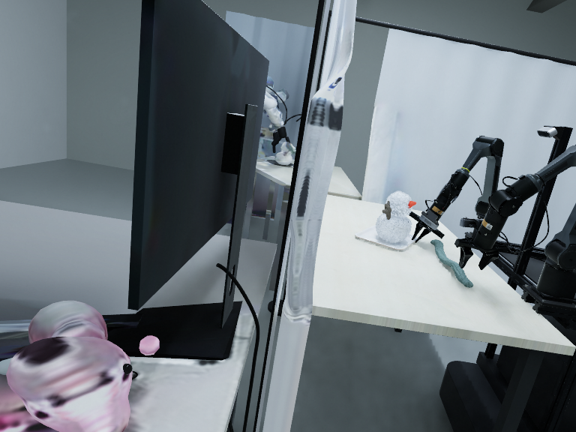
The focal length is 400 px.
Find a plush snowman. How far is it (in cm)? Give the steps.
Pixel: (391, 222)
Edge pixels: (386, 241), (408, 195)
Size in pixels = sqrt((408 - 386)**2 + (241 - 195)**2) = 51 px
Real size ~ 19.8 cm
Distance from the camera = focal length * real size / size in pixels = 400 * 19.8 / 51 = 155.3 cm
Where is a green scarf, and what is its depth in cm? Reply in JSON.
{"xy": [446, 261], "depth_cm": 137.2}
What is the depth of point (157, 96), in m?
0.40
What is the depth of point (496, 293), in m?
1.23
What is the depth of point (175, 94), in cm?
44.4
